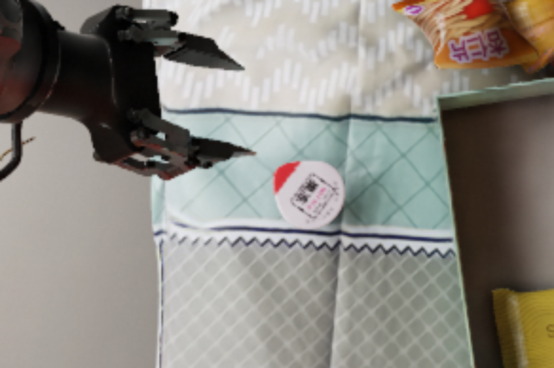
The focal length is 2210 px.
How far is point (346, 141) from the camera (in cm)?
149.2
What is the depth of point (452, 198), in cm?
147.6
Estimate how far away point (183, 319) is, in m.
1.472
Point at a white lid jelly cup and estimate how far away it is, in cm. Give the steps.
Pixel: (313, 202)
Edges: (275, 195), (345, 195)
Size in pixels = 345 - 275 = 70 px
Actual size ≈ 4.6 cm
Distance = focal length * actual size / size in pixels = 2210 * 4.6 / 70 = 145.2 cm
